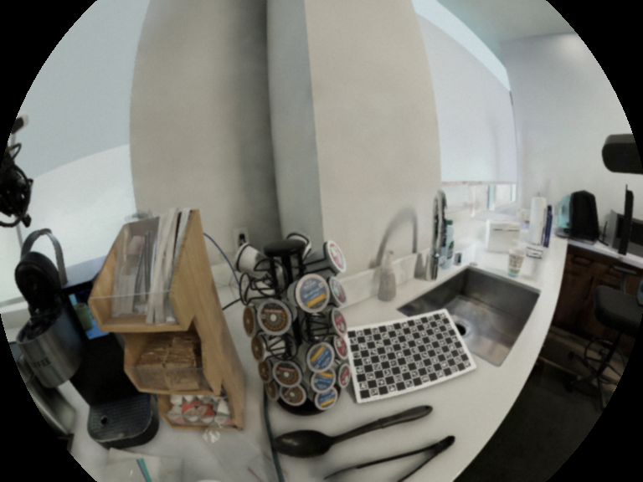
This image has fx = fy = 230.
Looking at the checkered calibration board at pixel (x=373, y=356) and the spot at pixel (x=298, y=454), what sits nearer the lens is the spot at pixel (x=298, y=454).
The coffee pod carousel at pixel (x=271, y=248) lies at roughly 31.3 cm from the camera.
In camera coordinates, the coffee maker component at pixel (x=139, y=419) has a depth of 25.0 cm.
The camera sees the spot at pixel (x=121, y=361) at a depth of 29.2 cm.
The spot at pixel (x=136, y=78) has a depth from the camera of 56.2 cm.
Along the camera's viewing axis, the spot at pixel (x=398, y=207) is 79.7 cm out.
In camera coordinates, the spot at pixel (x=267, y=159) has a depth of 95.2 cm.
